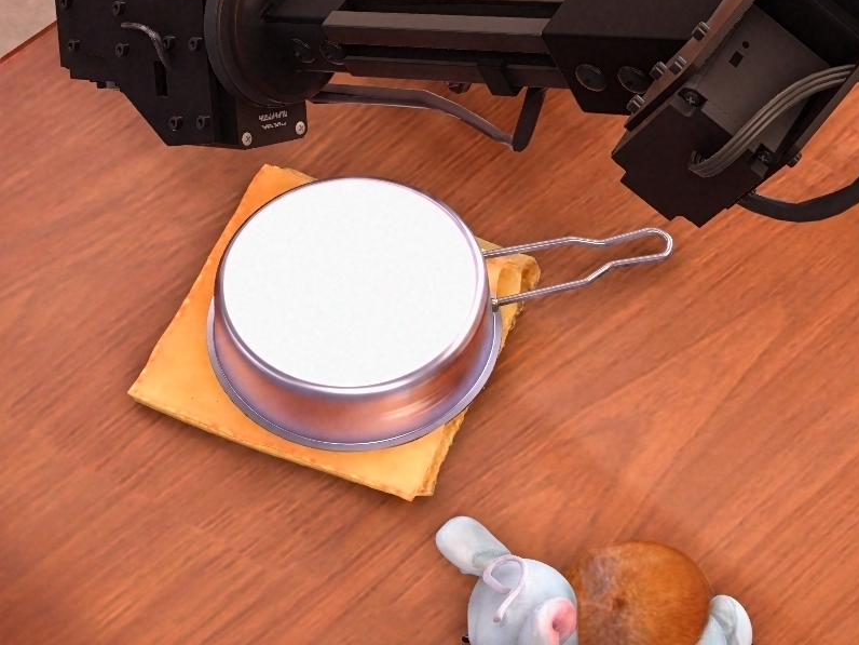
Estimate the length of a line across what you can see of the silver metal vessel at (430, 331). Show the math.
Real size: about 7.9 cm
Opposite edges: (411, 441), (453, 210)
Apparent size = sqrt((453 - 411)^2 + (441 - 210)^2) = 235 px
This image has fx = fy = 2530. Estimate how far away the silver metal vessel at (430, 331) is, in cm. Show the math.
Distance from the camera = focal length * real size / apparent size = 2530 * 7.9 / 235 = 85.1 cm
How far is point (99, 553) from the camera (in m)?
0.805
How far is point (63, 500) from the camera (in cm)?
81.6
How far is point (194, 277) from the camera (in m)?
0.868
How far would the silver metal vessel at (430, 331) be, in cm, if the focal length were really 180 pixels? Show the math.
Distance from the camera = focal length * real size / apparent size = 180 * 7.9 / 235 = 6.1 cm
